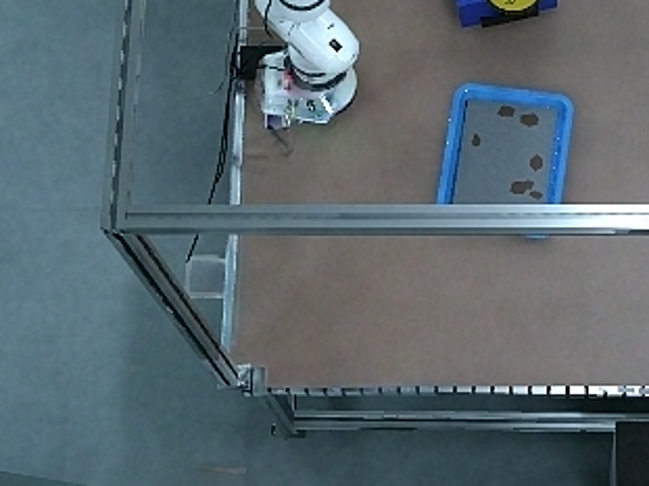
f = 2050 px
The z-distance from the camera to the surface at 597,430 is 4.88 meters.
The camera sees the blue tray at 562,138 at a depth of 4.45 meters.
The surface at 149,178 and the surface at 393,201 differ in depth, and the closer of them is the surface at 393,201.
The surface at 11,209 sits 5.38 meters from the camera.
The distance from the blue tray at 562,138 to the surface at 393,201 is 0.39 meters.
